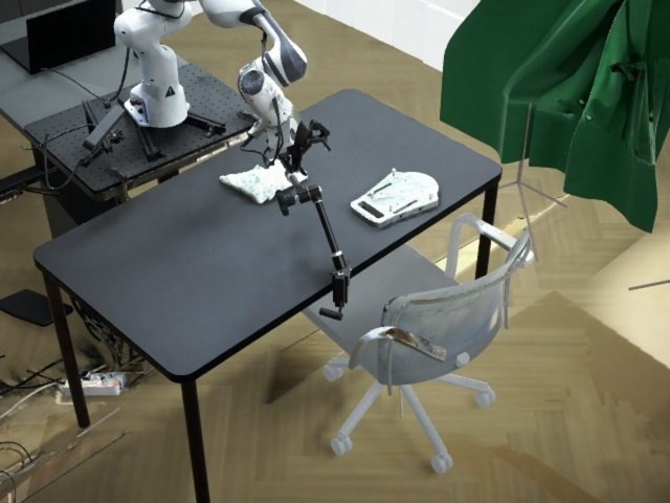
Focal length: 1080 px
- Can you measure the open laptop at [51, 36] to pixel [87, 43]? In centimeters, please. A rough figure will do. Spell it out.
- sixteen centimetres
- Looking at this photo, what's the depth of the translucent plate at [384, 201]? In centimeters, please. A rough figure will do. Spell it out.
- three hundred sixteen centimetres
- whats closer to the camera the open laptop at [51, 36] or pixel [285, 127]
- pixel [285, 127]
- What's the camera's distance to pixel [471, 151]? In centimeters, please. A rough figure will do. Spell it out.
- three hundred thirty-nine centimetres
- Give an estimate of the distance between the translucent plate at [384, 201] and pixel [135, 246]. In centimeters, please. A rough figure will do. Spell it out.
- seventy-three centimetres
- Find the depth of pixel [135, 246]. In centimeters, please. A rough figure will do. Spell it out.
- three hundred three centimetres
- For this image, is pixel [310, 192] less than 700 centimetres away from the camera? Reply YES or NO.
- YES
